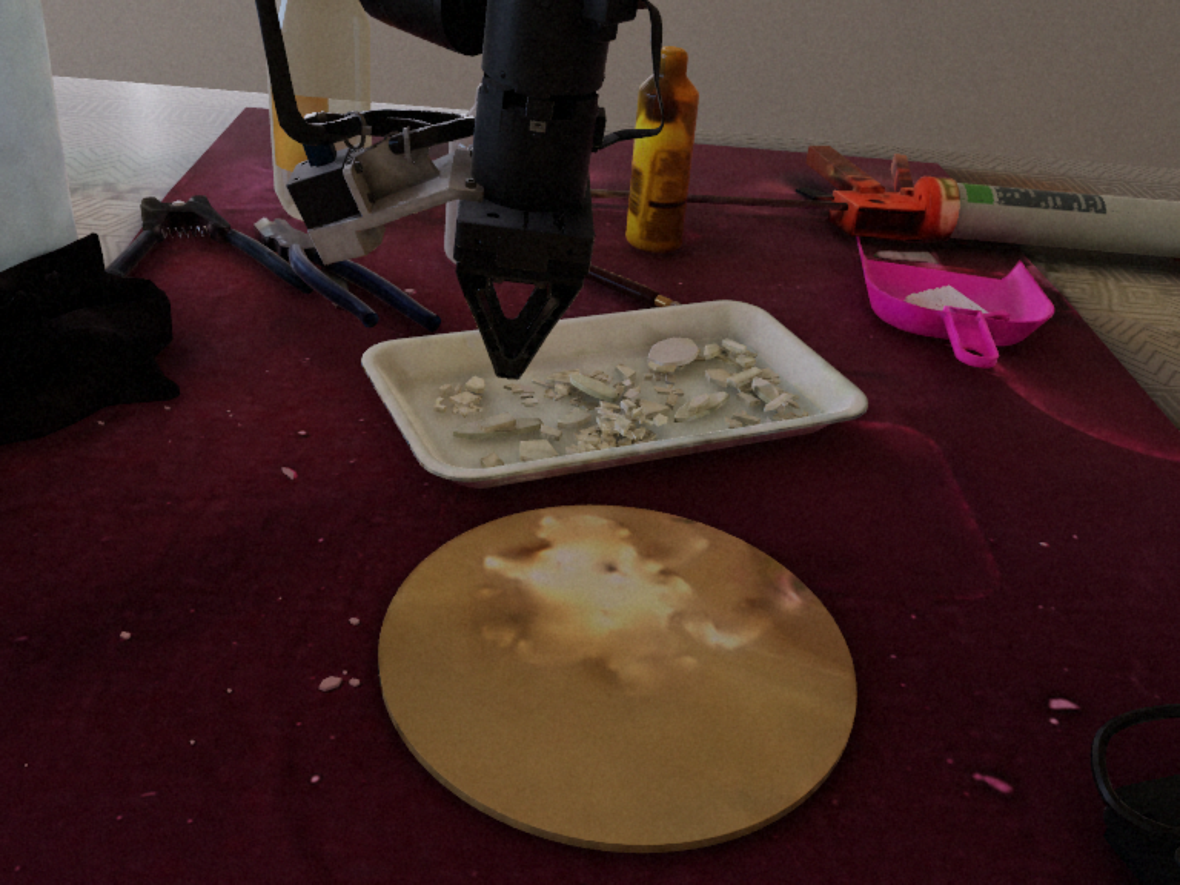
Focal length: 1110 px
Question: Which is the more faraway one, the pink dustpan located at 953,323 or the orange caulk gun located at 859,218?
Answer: the orange caulk gun

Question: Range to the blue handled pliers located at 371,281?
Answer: 0.745 meters

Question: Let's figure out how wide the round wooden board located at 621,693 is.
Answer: 0.202 meters

